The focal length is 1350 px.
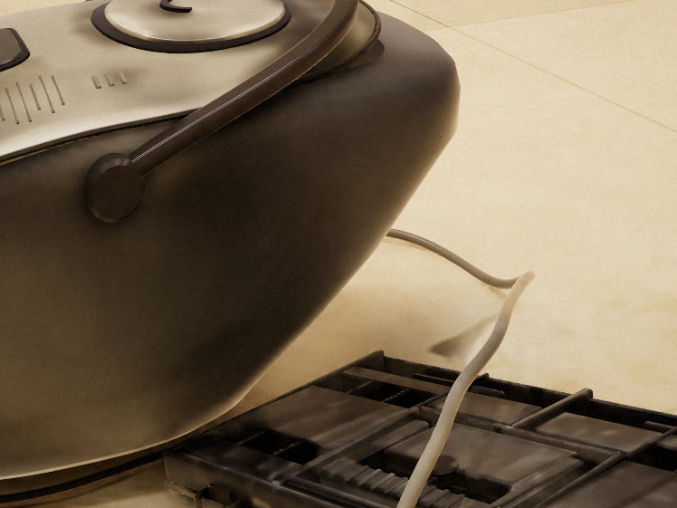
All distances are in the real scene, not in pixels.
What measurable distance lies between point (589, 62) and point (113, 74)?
844 mm

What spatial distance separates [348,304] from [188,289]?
0.831ft

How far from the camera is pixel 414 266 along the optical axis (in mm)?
956

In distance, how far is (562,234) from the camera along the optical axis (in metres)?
1.003

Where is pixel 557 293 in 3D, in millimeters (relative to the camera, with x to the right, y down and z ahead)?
(148, 27, 911)

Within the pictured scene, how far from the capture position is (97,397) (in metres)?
0.667

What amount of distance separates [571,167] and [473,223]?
146 millimetres

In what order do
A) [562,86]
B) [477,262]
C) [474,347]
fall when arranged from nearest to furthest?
[474,347] < [477,262] < [562,86]

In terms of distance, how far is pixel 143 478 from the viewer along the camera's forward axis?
2.358ft

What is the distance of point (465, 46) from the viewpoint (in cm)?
147.3

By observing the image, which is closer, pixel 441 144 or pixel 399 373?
pixel 441 144

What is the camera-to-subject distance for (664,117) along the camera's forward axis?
1.242 metres

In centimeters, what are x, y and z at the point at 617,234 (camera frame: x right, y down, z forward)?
(20.7, -1.5, 100.1)

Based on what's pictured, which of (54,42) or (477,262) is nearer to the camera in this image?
(54,42)

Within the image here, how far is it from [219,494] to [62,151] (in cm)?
18.6

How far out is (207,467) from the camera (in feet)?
2.222

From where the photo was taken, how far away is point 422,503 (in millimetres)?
590
